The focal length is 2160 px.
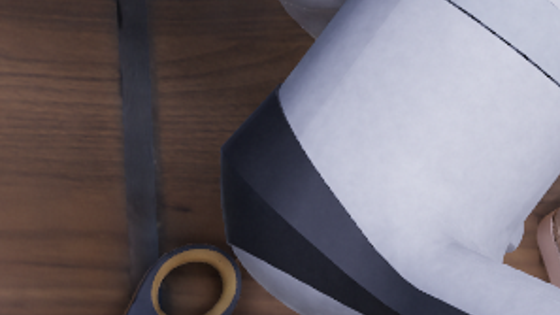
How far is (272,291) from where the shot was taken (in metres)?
0.745

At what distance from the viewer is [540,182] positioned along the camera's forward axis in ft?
2.413

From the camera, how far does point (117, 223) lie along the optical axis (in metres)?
1.031

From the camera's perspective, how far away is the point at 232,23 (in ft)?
3.572

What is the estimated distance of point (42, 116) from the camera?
1035 mm

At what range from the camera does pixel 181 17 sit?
108.0cm

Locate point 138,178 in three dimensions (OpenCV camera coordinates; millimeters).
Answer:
(-68, 10, 1043)

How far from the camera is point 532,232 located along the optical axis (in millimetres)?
1110

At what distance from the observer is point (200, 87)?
107.1 centimetres

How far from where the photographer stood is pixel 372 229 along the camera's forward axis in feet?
2.317

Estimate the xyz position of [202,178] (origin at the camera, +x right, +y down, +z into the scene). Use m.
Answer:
(-0.038, 0.010, 1.055)

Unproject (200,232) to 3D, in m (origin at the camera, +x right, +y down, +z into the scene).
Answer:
(-0.038, 0.036, 1.045)
